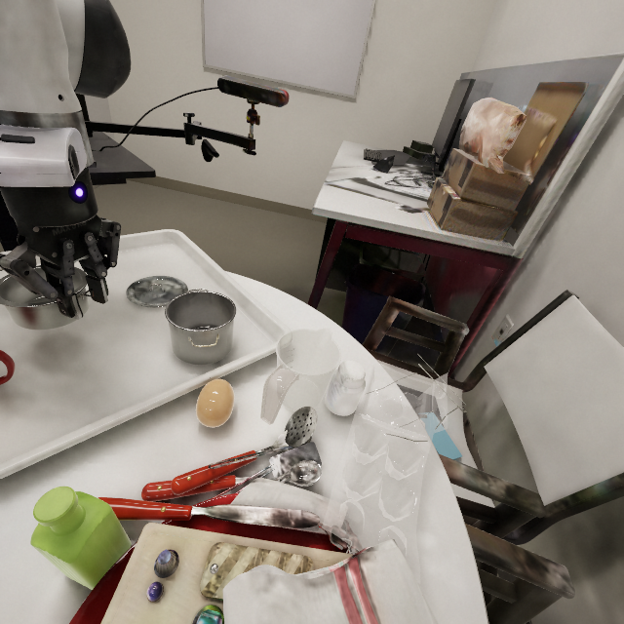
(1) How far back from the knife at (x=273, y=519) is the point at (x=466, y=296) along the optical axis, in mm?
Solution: 1280 millimetres.
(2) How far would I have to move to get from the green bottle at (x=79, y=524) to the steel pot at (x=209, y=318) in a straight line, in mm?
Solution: 329 millimetres.
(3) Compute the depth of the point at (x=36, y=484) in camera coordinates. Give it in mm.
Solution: 311 millimetres.
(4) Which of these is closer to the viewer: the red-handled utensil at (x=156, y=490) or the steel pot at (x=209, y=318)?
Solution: The red-handled utensil.
